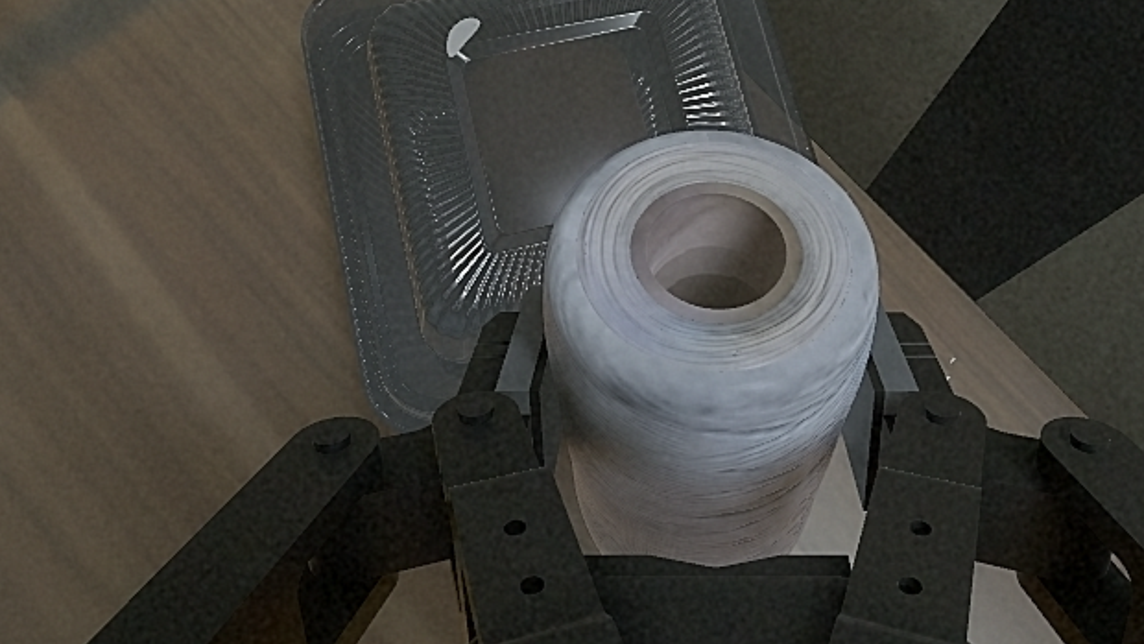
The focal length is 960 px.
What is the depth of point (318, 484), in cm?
12.1
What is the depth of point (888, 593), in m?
0.097
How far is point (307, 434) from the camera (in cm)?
13.0
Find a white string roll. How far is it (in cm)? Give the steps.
Pixel: (663, 393)
Edge pixels: (544, 345), (872, 345)
Size in pixels = 872 - 544 = 328 px
Physical size ~ 4.5 cm
Depth = focal length * physical size / size in pixels = 960 * 4.5 / 328 = 13.2 cm
